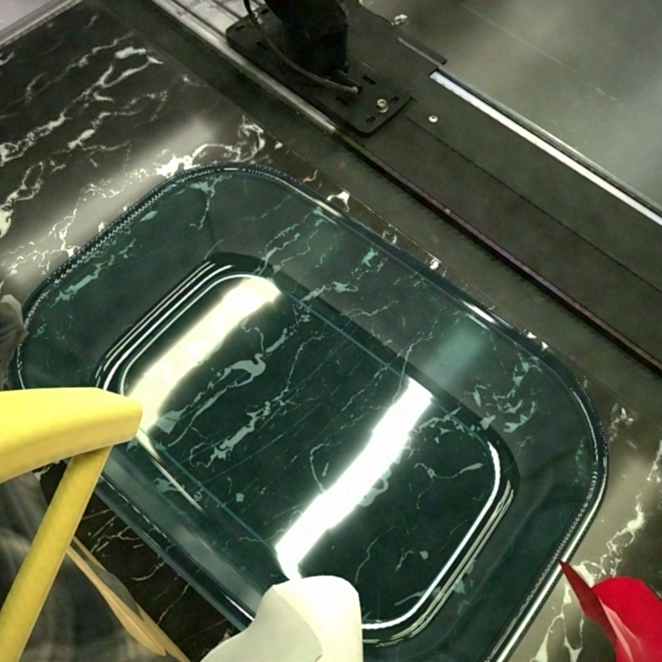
am i right that the point at [298, 39] is further from camera than the point at [76, 659]
Answer in JSON. -> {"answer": true}
What's the camera's distance to the point at [364, 139]? Answer in millimeters. Answer in JSON. -> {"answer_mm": 596}
Where along the depth axis is the point at [412, 93], counting from the camera? Answer in millimeters. Answer in JSON. -> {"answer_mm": 619}
What's the straight distance from the point at [364, 139] over to the point at [76, 659]? Answer in millimeters. Answer in JSON. -> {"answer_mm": 476}
What's the camera's distance to the point at [79, 199]? Answer in millimeters. Answer in JSON. -> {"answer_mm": 562}
For this image, determine the depth of the point at [589, 139]. Answer in millimeters. Answer in JSON. -> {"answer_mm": 602}
